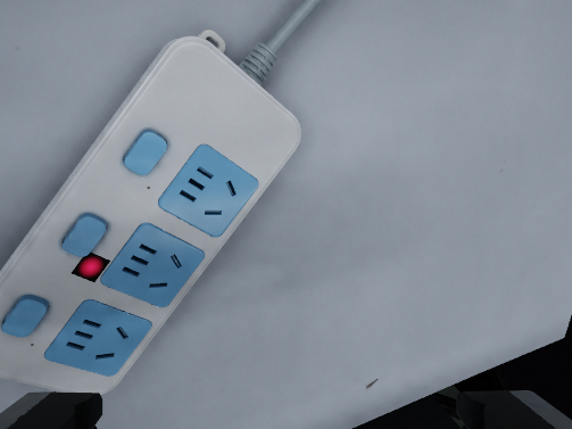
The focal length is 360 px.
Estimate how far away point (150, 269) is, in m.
0.163
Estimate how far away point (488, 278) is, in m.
0.312
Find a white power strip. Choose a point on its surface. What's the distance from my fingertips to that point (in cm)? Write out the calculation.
Where the fingertips would meet: at (278, 421), depth: about 8.1 cm
White power strip: at (160, 236), depth: about 16.0 cm
Forward = object depth - fingertip depth = 16.0 - 8.1 = 7.9 cm
Right of the fingertips: about -5.1 cm
Down from the fingertips: about -2.9 cm
Total distance = sqrt(forward^2 + right^2 + down^2) = sqrt(7.9^2 + (-5.1)^2 + (-2.9)^2) = 9.8 cm
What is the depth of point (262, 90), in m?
0.156
